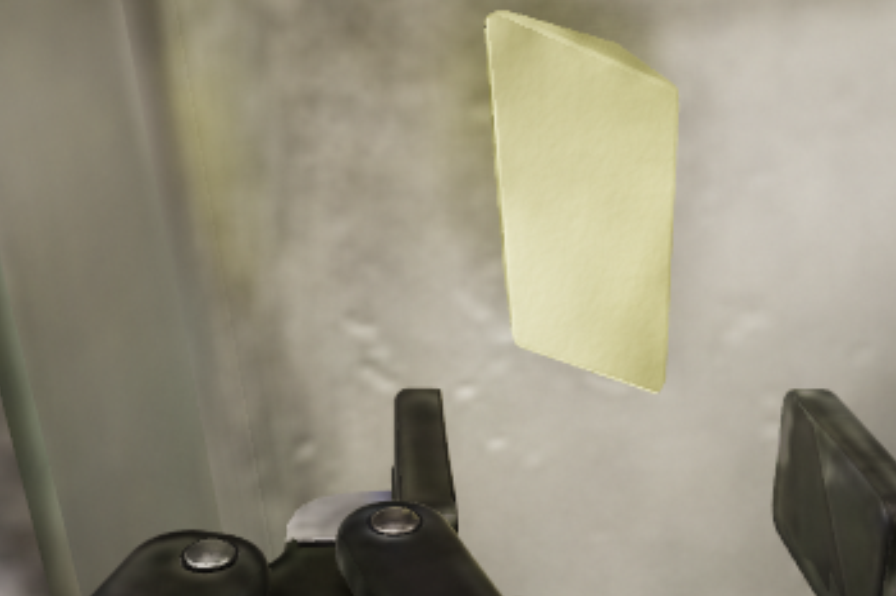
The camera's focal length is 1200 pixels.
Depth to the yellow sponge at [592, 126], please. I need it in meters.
0.256 m
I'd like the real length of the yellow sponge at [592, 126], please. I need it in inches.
2.8 in
